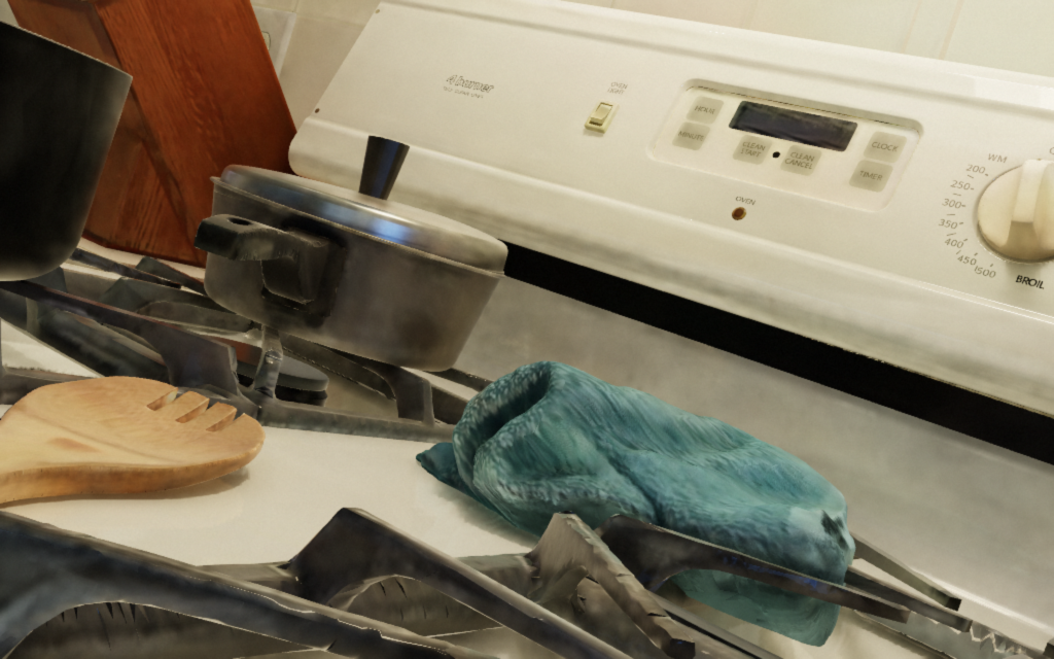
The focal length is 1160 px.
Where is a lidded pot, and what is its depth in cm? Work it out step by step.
Position in the image: (274, 288)
Edge pixels: (318, 343), (357, 230)
Apparent size = √((357 - 318)² + (343 - 230)²) = 120 px
Real size ≈ 5.8 cm
Distance = focal length × real size / apparent size = 1160 × 5.8 / 120 = 56.1 cm
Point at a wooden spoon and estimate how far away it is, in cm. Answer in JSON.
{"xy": [93, 415], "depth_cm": 35.9}
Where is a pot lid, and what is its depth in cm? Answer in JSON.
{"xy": [411, 226], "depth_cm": 54.4}
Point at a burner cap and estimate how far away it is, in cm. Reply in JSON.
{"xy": [291, 373], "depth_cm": 60.6}
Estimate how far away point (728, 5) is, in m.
0.792
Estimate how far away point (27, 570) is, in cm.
19.2
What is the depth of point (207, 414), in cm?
39.6
